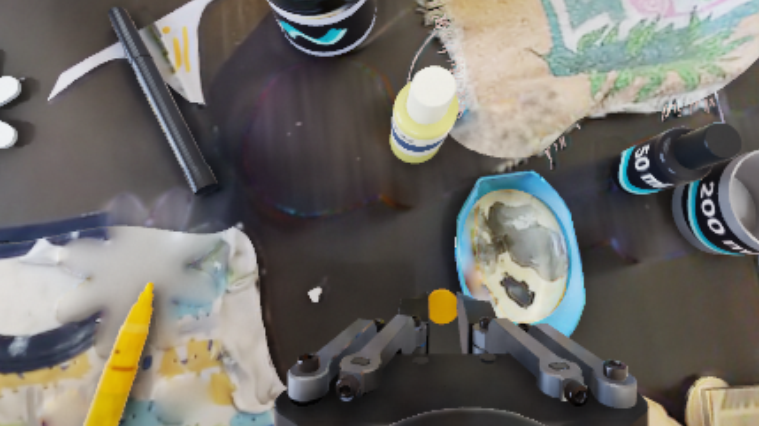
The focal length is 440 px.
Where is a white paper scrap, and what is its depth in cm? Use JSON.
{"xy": [174, 64], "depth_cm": 30.3}
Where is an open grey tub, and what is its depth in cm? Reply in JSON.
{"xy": [712, 207], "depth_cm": 26.9}
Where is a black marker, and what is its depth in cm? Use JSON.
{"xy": [160, 98], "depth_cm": 28.4}
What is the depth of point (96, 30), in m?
0.307
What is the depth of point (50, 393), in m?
0.256
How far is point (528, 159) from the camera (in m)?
0.310
